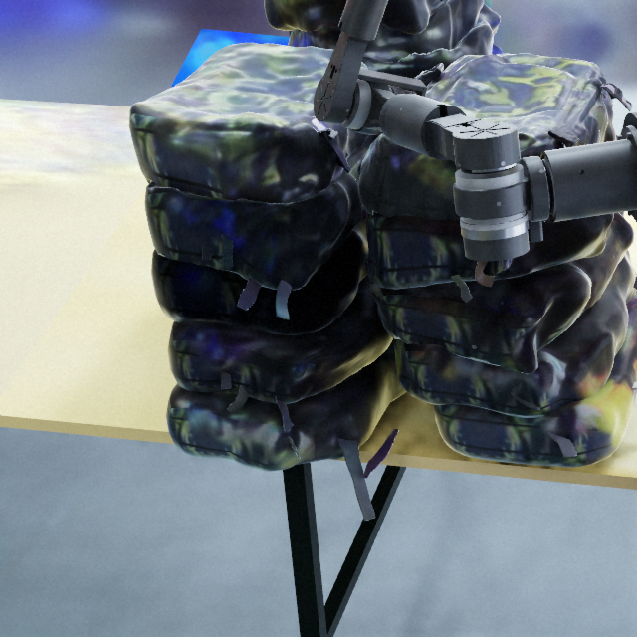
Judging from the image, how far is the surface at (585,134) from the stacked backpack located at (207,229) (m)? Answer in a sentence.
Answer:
Measured point to point, the surface at (585,134) and the stacked backpack located at (207,229) are 0.64 m apart.
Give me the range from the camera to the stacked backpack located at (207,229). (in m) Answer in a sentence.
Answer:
The stacked backpack located at (207,229) appears at a camera distance of 4.12 m.
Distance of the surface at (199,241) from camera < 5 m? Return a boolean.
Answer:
True
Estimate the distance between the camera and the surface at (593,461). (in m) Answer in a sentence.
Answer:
Relative to the camera, the surface at (593,461) sits at a depth of 4.20 m.
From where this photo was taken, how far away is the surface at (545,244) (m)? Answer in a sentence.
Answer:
The estimated depth of the surface at (545,244) from the camera is 4.05 m.
